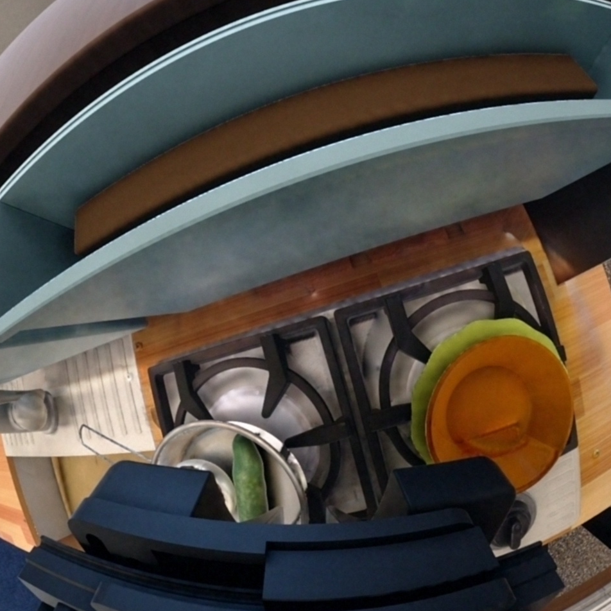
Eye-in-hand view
Operator: For the tap lever at (30, 402) and the orange container at (525, 391), which is farther from the camera? Answer in a sentence.
Robot: The tap lever is the more distant one.
Operator: Please tell me whether point (588, 506) or point (381, 33) is farther from the camera. Answer in a sentence.
Robot: Point (588, 506) sits farther back.
Operator: Work out how far point (350, 34) is from the camera's viewpoint. Answer in a sentence.
Robot: The depth is 6.2 centimetres.
Operator: checking depth order, point (581, 493) or point (537, 53) nearer the camera? Answer in a sentence.
Robot: Point (537, 53) is nearer the lens.
